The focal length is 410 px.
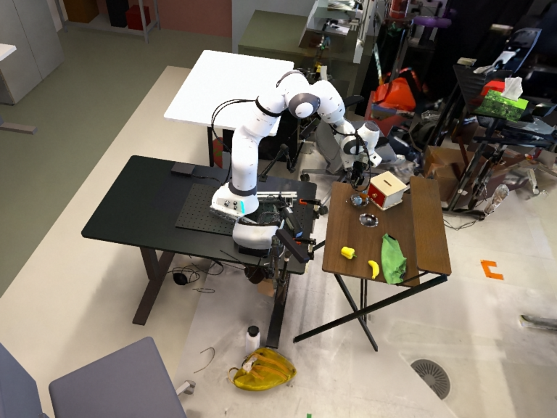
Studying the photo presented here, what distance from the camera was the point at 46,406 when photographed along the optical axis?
204.4 cm

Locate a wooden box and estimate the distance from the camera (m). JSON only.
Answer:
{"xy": [383, 194], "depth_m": 2.134}

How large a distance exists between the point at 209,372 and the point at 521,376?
175.9 centimetres

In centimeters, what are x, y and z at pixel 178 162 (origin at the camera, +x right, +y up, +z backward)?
(-54.4, 25.0, -221.5)

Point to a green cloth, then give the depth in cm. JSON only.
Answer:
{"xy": [394, 260], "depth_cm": 192.1}

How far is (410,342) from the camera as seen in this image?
242.2 centimetres

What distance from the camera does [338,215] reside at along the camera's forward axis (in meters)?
2.134

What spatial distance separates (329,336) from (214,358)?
679 millimetres

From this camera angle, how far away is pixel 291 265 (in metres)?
1.823

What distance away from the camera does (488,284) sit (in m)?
2.761

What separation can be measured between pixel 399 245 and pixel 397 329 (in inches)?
28.57

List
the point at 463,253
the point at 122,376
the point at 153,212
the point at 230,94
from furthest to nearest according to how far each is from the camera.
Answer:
the point at 463,253, the point at 230,94, the point at 153,212, the point at 122,376

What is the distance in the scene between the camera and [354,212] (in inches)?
85.07

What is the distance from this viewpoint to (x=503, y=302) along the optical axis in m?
2.665

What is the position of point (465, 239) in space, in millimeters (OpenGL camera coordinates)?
(1390, -223, -3032)

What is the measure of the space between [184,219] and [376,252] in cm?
93.5

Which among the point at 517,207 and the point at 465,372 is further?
the point at 517,207

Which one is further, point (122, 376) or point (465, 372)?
point (465, 372)

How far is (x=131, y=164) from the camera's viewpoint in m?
2.222
